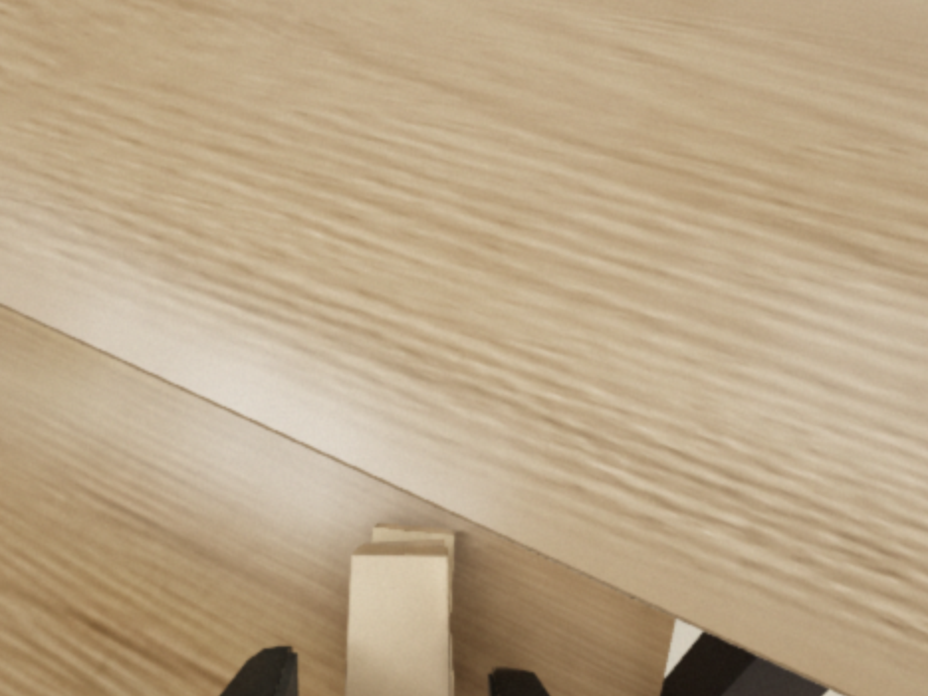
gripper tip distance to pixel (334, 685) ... 6.8 centimetres.
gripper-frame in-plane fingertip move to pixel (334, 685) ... 2.4 centimetres left, 4.0 centimetres down.
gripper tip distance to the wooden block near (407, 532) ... 5.3 centimetres.
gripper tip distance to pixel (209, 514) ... 10.4 centimetres.
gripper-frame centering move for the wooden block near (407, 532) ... 0.2 centimetres right, 1.3 centimetres up.
